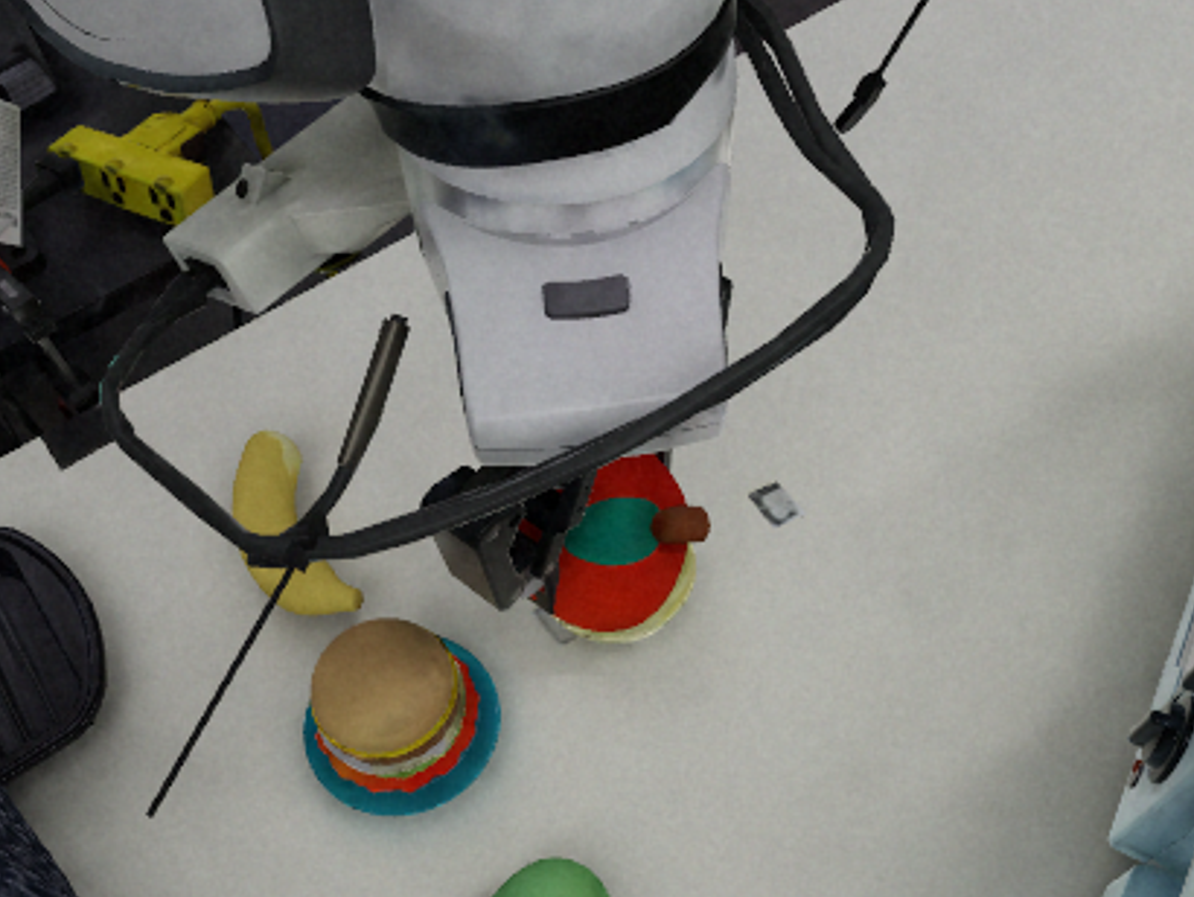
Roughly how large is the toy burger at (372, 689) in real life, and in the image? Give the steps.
Real size ≈ 8.2 cm
Opposite edges: (329, 646), (451, 768)
Size in pixels = √((451 - 329)² + (768 - 646)²) = 173 px
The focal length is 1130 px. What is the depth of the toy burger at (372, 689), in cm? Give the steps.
Distance from the camera = focal length × real size / size in pixels = 1130 × 8.2 / 173 = 53.6 cm
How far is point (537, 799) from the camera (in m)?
0.547
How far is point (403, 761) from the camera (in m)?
0.522
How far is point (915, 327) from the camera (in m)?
0.667
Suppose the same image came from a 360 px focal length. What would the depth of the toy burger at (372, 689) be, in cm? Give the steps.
Distance from the camera = focal length × real size / size in pixels = 360 × 8.2 / 173 = 17.1 cm
